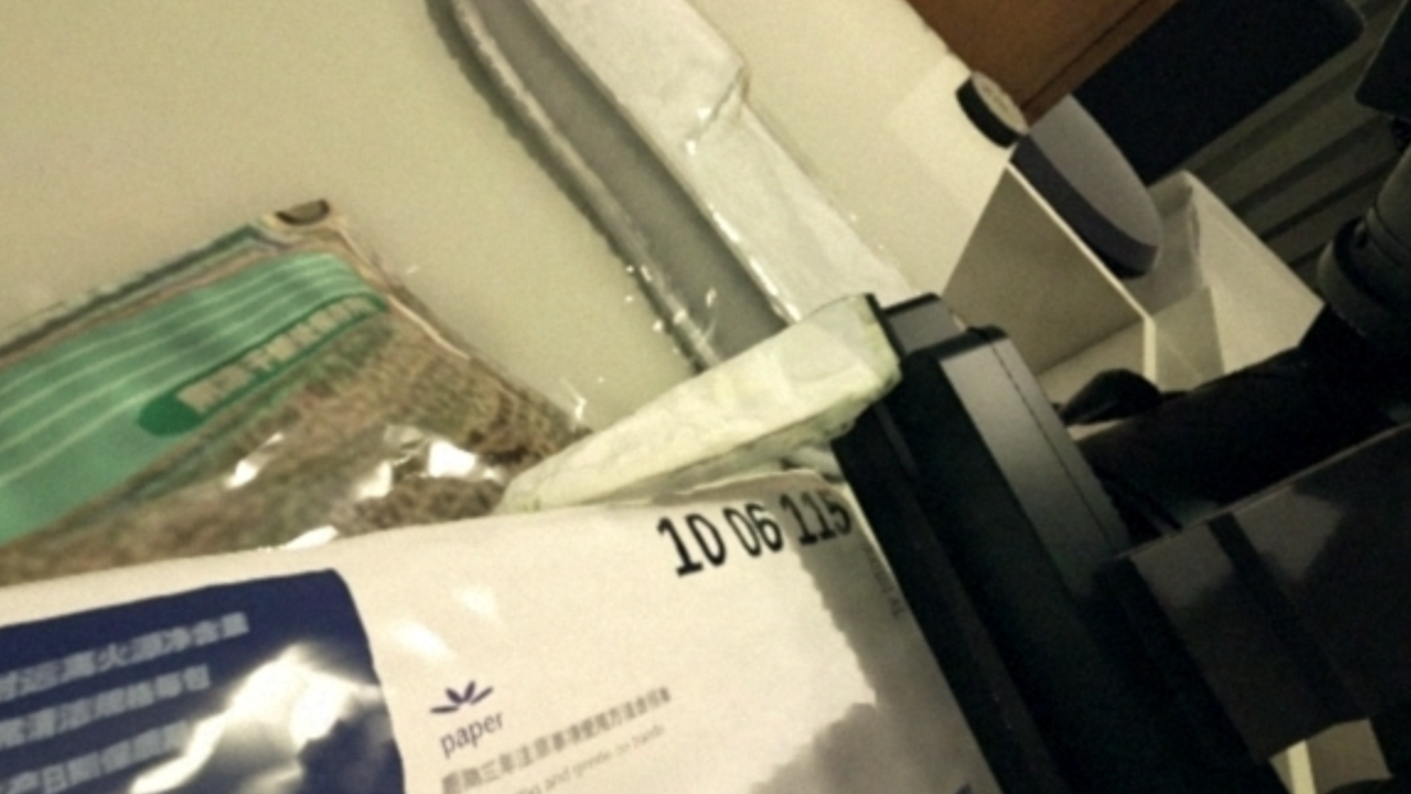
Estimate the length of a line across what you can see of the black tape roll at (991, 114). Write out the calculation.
True size ≈ 5.9 cm
Opposite edges: (962, 83), (1018, 139)
Size in pixels = √((1018 - 962)² + (139 - 83)²) = 79 px
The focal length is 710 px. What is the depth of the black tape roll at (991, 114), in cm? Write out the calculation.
Distance from the camera = focal length · true size / size in pixels = 710 · 5.9 / 79 = 53.0 cm
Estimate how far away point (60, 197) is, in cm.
15.1
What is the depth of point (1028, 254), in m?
0.750
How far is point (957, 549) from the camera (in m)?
0.125
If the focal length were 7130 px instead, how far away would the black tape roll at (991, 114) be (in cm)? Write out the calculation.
Distance from the camera = focal length · true size / size in pixels = 7130 · 5.9 / 79 = 532.5 cm
